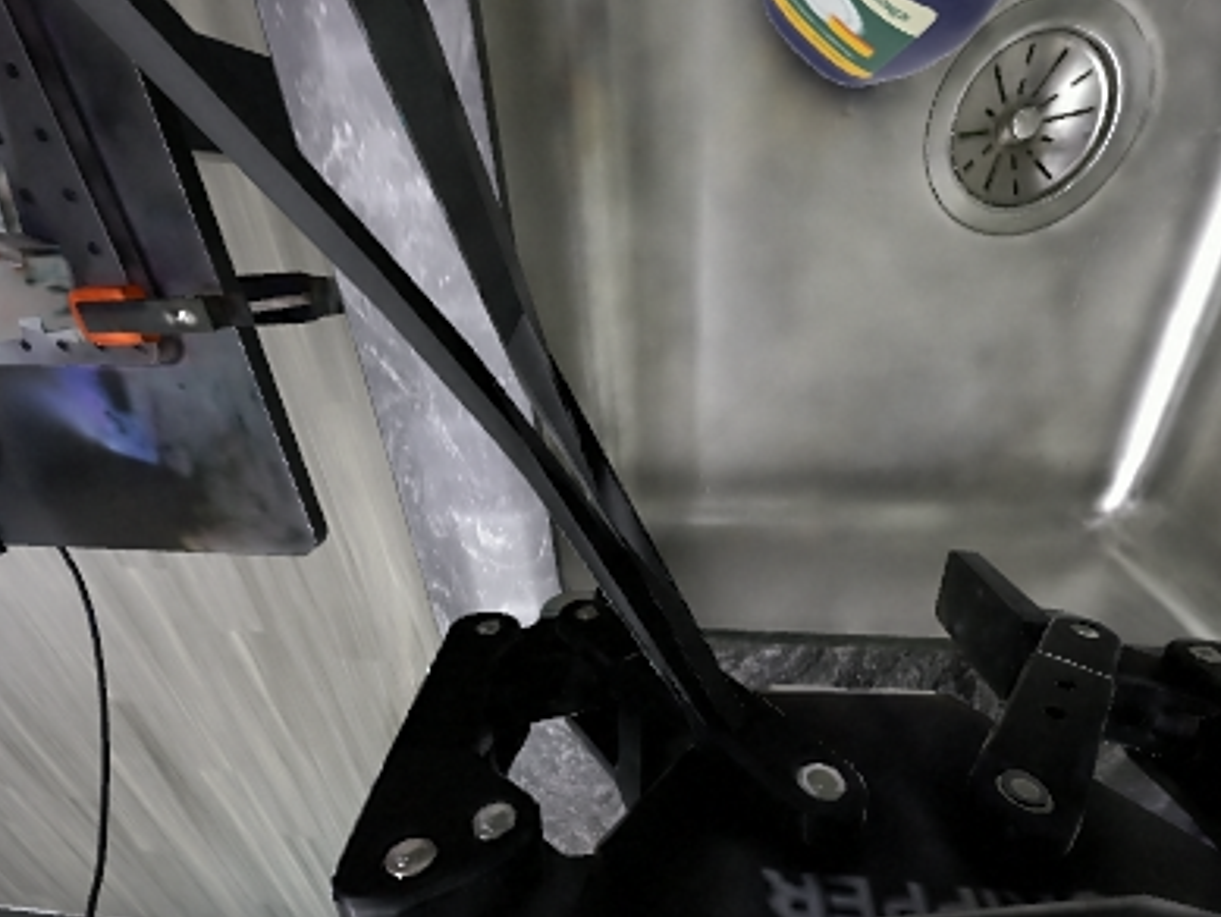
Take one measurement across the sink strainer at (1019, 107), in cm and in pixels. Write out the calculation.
True size ~ 8.2 cm
Opposite edges: (981, 69), (1077, 165)
Size in pixels = sqrt((1077 - 981)**2 + (165 - 69)**2) = 136 px
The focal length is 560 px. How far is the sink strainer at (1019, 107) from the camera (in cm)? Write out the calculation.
Depth = focal length * true size / size in pixels = 560 * 8.2 / 136 = 33.8 cm
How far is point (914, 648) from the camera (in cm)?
32.6
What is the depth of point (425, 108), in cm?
3.9
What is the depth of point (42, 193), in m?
0.291
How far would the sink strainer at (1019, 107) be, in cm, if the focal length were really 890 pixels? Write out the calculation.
Depth = focal length * true size / size in pixels = 890 * 8.2 / 136 = 53.7 cm
